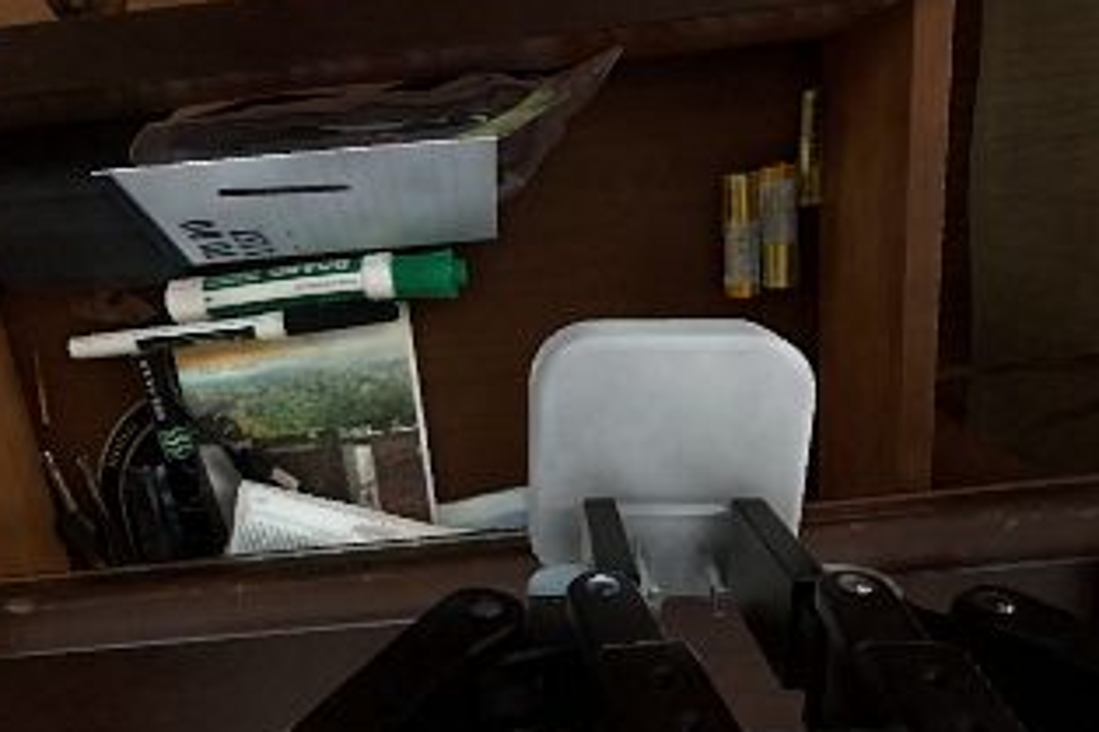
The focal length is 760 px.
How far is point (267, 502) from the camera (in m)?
0.316
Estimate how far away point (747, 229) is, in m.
0.301
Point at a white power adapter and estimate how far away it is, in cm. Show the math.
Pixel: (638, 436)
Endpoints: (528, 467), (805, 467)
Size in pixels = 805 − 528 = 277 px
Actual size ≈ 5.9 cm
Depth = focal length × actual size / size in pixels = 760 × 5.9 / 277 = 16.2 cm
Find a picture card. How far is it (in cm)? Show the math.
Pixel: (369, 390)
Endpoints: (224, 440), (423, 412)
Size in pixels = √((423 − 224)² + (440 − 412)²) = 201 px
Actual size ≈ 8.7 cm
Depth = focal length × actual size / size in pixels = 760 × 8.7 / 201 = 32.9 cm
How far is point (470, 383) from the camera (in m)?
0.335
